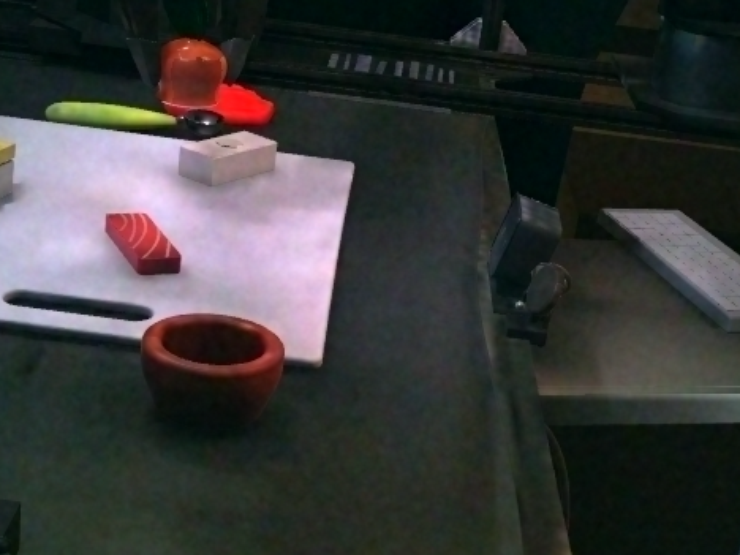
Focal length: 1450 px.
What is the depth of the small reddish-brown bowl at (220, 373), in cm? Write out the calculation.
Actual size ≈ 6.6 cm
Edges: (142, 371), (282, 371)
Size in the image = 282 − 142 = 140 px
Distance from the camera = focal length × actual size / size in the image = 1450 × 6.6 / 140 = 68.4 cm
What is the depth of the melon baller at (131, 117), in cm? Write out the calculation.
Actual size ≈ 13.4 cm
Edges: (46, 111), (222, 124)
Size in the image = √((222 − 46)² + (124 − 111)²) = 176 px
Distance from the camera = focal length × actual size / size in the image = 1450 × 13.4 / 176 = 110.4 cm
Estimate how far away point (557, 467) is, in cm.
141.8
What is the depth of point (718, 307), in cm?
158.5
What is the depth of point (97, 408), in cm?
70.3
